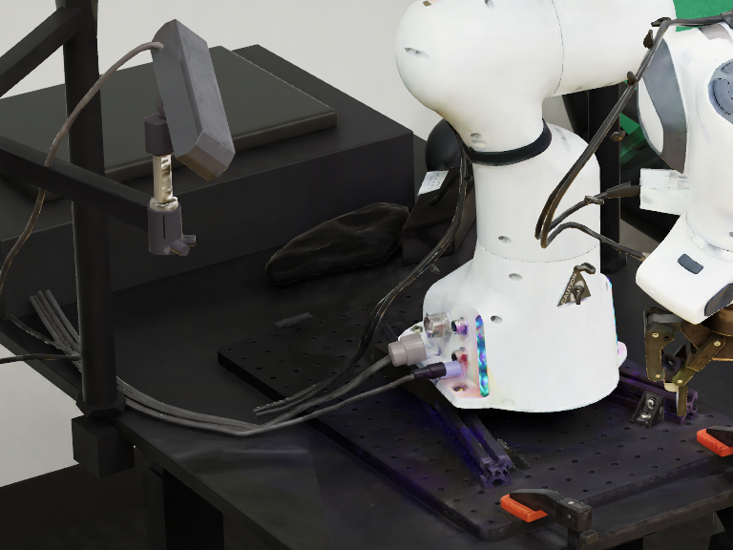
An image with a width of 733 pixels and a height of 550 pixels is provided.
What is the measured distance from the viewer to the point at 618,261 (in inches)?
147.82

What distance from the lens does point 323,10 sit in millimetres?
4957

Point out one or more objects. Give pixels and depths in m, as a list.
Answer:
- black pouch (353, 246): 3.768 m

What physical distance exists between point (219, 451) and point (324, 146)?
0.523 meters

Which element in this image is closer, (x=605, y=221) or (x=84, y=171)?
(x=84, y=171)

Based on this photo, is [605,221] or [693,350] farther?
[605,221]

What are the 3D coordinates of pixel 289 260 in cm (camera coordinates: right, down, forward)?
(-7.6, -1.5, 374.6)

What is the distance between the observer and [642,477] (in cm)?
332.7

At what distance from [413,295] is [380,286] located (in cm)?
6.1

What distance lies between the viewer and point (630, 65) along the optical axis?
3277 mm

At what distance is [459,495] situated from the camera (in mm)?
3306

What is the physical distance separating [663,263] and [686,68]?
0.495 ft

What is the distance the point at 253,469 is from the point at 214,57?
76.2 cm

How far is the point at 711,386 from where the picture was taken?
11.547ft

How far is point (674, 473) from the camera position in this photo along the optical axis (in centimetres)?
334.3

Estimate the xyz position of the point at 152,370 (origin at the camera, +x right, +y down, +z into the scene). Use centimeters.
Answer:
(-20.4, 9.0, 358.2)

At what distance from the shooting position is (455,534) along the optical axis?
326.6 cm

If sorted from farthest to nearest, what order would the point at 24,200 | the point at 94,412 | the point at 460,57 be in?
the point at 24,200 > the point at 94,412 > the point at 460,57
